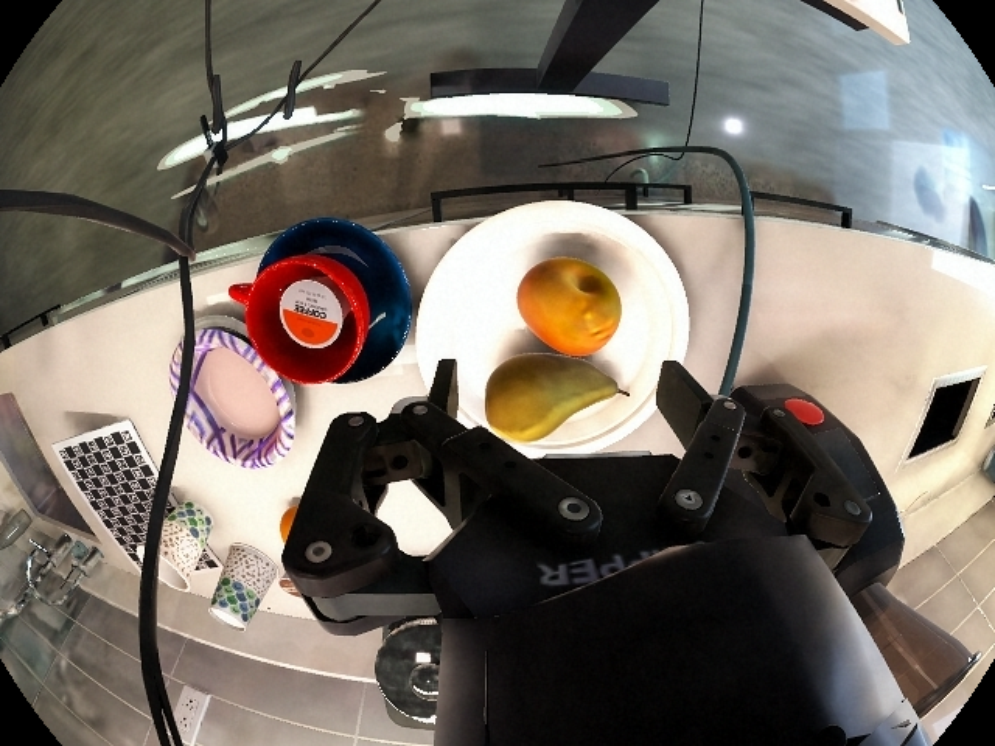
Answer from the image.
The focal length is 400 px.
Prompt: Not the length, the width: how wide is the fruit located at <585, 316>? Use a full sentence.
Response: The span of the fruit located at <585, 316> from edge to edge is 7.1 cm.

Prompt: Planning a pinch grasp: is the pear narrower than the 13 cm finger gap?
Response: Yes.

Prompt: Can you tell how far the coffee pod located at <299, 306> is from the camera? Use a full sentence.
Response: The z-distance from the camera to the coffee pod located at <299, 306> is 24.7 cm.

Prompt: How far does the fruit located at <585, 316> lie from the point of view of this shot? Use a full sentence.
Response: The z-distance from the camera to the fruit located at <585, 316> is 24.0 cm.

